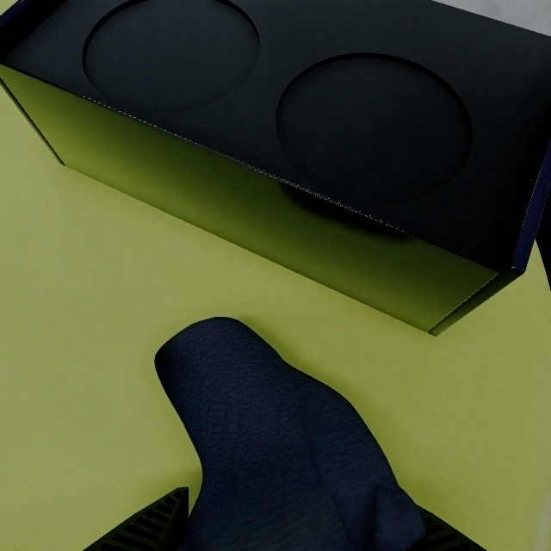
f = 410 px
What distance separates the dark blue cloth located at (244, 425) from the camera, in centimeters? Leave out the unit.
15.8
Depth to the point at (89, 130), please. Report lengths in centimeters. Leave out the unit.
19.7
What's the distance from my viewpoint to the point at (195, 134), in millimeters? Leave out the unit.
173
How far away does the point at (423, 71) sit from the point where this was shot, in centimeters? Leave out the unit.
19.0
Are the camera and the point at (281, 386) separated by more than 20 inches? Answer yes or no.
No.
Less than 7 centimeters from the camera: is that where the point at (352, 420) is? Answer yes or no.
No.
